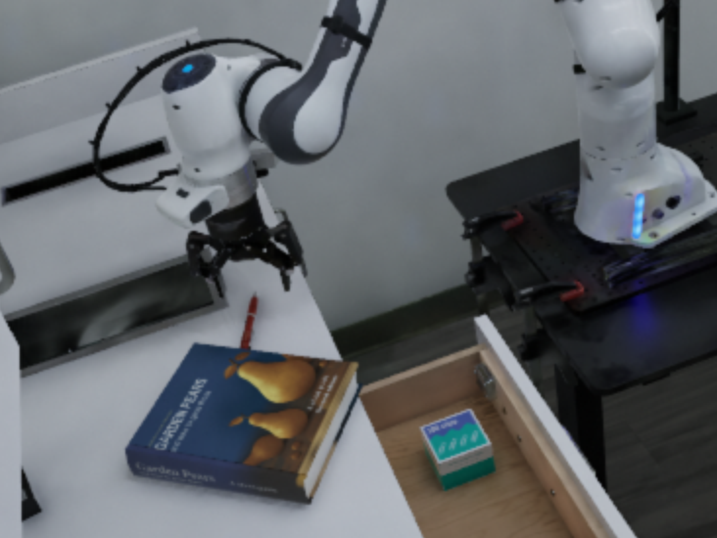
Between the book located at (x=275, y=411) and point (x=104, y=313), the greater distance from the camera belongs to point (x=104, y=313).
The range from the camera to point (x=138, y=110) is 2.04 m.
Point (x=447, y=147) is at a depth of 2.39 m.
Along the camera's viewing axis, point (x=343, y=100) is 1.21 m out.
Measured from the camera, point (x=10, y=137) is 2.03 m away.
Point (x=463, y=36) is at a depth of 2.24 m.
The z-distance from the camera to point (x=202, y=165) is 1.24 m.
Measured in 3D, the distance from point (x=10, y=137) to the book located at (x=275, y=411) is 1.07 m.
